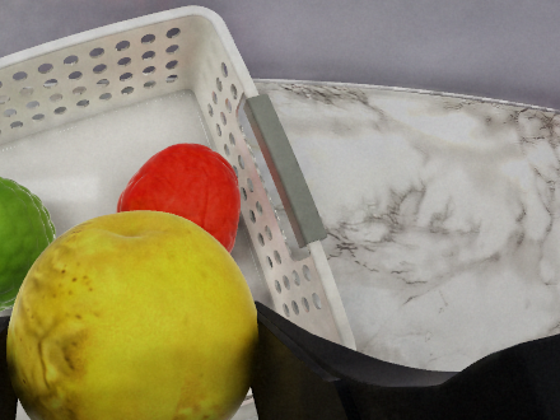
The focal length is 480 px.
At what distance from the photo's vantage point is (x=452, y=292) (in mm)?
337

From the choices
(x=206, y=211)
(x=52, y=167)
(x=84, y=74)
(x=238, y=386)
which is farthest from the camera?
(x=52, y=167)

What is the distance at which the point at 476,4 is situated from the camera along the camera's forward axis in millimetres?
289

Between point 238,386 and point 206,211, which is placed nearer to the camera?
point 238,386

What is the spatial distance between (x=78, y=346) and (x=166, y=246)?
1.26 inches

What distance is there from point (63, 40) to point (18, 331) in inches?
7.04

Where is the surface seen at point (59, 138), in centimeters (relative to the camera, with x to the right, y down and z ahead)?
(-14.2, -4.9, 28.9)

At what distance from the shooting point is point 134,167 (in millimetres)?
296

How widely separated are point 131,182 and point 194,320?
0.502ft

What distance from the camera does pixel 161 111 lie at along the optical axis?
1.024 ft

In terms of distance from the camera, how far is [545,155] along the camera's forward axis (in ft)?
1.320

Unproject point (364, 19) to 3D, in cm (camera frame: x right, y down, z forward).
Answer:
(6.0, -12.4, 30.2)

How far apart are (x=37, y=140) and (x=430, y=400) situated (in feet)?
0.974

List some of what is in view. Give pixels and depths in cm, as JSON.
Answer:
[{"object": "yellow fake fruit", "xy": [120, 306], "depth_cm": 10.0}, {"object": "white plastic basket", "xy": [74, 186], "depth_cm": 28.3}]

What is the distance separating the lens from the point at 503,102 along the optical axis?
1.404 ft

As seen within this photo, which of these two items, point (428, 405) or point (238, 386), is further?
point (238, 386)

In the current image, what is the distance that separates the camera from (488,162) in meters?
0.379

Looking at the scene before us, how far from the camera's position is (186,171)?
0.779 ft
